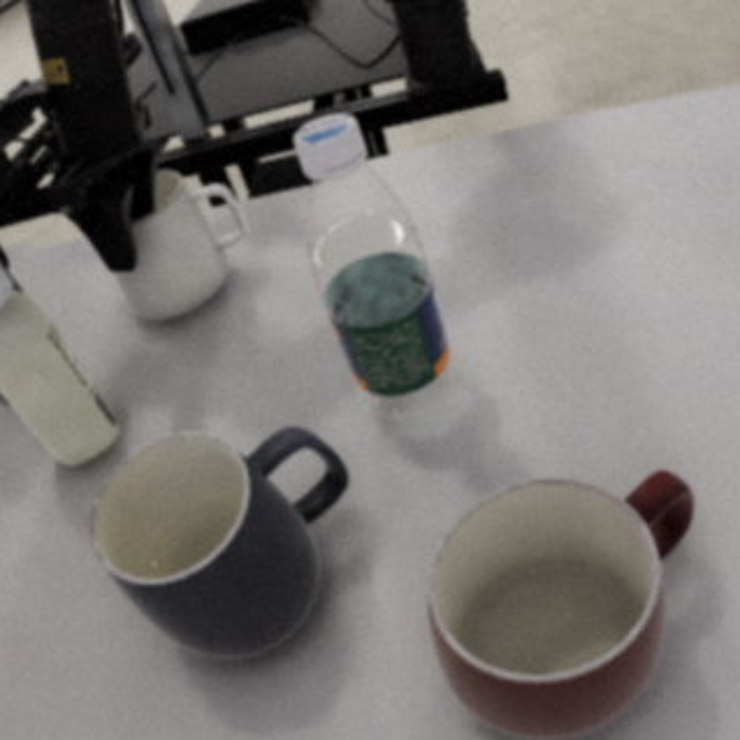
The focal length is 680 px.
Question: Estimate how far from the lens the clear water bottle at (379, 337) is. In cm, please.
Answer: Approx. 34.1 cm

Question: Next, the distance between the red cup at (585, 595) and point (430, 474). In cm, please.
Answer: Approx. 11.3 cm

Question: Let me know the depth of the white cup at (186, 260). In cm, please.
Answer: Approx. 49.9 cm

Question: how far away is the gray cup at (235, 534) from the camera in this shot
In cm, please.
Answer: Approx. 26.5 cm

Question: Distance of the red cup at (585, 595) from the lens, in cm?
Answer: Approx. 28.5 cm

